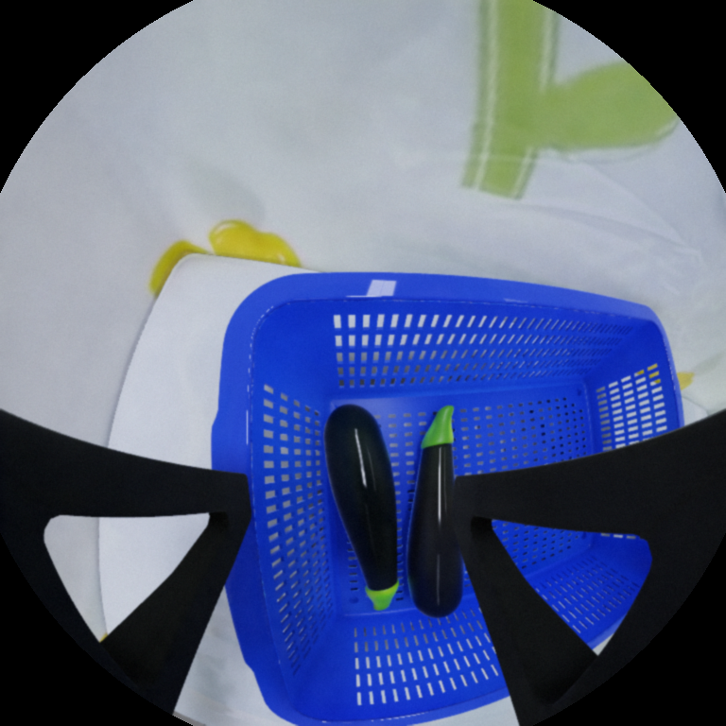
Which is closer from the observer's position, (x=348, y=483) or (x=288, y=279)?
(x=288, y=279)

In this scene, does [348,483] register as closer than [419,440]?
Yes

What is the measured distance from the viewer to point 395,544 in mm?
163

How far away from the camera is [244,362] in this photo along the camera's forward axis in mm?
115

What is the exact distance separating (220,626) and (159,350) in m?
0.280

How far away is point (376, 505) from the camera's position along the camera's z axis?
159mm

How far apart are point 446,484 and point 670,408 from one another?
0.230 metres

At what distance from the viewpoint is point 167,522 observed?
0.583 ft

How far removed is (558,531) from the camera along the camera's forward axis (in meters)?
0.192

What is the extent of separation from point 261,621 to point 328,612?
0.098m

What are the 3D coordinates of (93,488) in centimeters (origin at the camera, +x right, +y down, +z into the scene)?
(-3.5, 1.6, 2.1)

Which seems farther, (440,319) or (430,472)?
(430,472)

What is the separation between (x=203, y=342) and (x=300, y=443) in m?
0.146

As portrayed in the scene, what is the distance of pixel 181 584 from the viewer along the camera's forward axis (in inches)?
1.39

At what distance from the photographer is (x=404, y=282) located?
0.132 m

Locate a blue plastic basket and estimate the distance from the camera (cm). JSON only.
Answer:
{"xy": [299, 362], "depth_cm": 16.1}

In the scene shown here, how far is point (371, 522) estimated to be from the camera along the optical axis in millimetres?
156

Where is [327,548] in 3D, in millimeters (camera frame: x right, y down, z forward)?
(-26, 138, 172)
